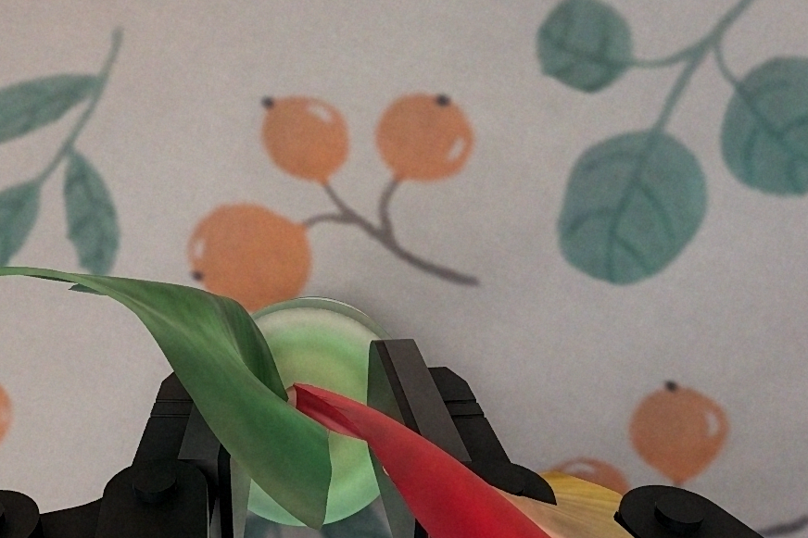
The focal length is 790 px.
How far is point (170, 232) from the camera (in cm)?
19.1
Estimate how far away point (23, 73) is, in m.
0.19
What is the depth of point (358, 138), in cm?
18.8
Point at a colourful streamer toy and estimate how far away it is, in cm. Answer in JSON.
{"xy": [297, 388], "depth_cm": 11.0}
